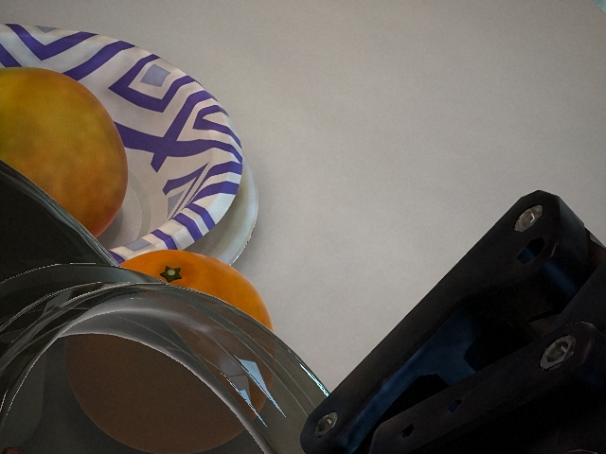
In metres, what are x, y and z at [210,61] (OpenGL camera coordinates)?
(-0.041, 0.073, -0.620)

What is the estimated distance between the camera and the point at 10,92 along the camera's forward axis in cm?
46.9

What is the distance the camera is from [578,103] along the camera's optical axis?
2.078 ft

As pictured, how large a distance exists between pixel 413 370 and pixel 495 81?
425 mm

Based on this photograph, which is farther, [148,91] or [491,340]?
[148,91]

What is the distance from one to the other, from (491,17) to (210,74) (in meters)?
0.155

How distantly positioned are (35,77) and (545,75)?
0.267 m

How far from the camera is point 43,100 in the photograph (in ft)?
1.526

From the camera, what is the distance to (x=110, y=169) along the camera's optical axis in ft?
1.566

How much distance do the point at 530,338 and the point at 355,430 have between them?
0.033 meters

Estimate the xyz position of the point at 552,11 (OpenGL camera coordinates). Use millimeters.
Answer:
(124, 107, -697)

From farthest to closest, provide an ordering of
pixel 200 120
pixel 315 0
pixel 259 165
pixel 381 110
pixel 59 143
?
pixel 315 0 > pixel 381 110 > pixel 259 165 > pixel 200 120 > pixel 59 143

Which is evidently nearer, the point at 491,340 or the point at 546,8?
the point at 491,340

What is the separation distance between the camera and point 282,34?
2.119ft

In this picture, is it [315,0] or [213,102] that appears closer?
[213,102]

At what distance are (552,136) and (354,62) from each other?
0.095 metres

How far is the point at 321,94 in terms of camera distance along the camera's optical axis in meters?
0.611

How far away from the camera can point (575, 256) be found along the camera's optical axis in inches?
8.65

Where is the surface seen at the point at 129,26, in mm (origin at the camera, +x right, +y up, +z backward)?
(-78, 91, -634)

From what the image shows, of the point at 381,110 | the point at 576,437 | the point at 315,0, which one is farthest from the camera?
the point at 315,0

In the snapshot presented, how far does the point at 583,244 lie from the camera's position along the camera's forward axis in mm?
226

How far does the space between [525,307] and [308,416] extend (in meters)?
0.042

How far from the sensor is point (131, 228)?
0.520 meters
